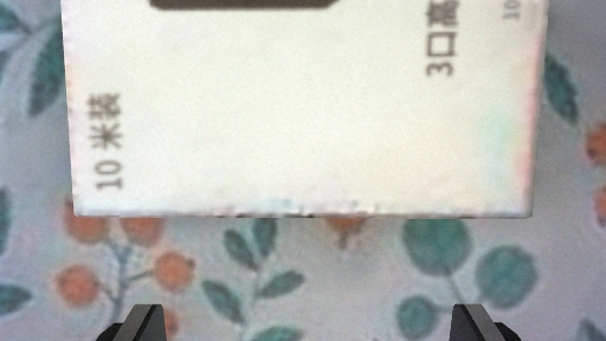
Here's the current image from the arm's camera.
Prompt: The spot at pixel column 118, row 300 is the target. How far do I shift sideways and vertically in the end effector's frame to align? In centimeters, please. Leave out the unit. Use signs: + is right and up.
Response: (-9.1, -4.0)

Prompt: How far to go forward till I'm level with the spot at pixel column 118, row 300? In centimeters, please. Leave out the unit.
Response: 6.7

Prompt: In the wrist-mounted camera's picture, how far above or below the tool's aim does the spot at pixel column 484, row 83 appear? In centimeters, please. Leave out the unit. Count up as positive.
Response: 6.8

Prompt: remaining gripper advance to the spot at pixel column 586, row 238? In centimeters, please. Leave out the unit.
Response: 7.2

